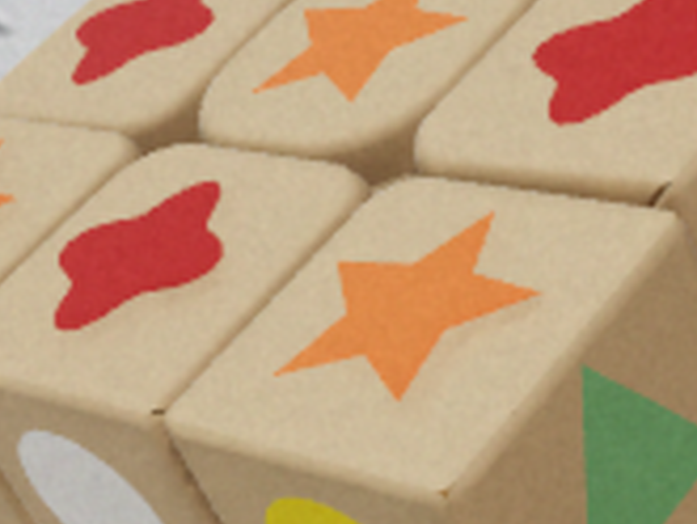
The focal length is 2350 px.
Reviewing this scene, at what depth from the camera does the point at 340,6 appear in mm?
213

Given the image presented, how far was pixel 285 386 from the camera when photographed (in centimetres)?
16.9

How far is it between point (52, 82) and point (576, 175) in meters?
0.070

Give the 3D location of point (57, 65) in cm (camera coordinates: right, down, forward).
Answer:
(-2.8, -1.9, 23.0)

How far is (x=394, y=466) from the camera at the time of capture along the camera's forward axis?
157mm

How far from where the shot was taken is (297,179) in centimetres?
19.1

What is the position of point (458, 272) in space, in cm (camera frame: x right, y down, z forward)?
(0.8, 0.1, 17.1)

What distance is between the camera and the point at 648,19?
18.7cm

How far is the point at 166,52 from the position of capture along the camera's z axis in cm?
22.1

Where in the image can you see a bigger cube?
(690, 361)

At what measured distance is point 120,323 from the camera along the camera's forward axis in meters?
0.185

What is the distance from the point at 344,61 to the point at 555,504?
5.7 cm

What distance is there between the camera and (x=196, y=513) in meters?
0.180
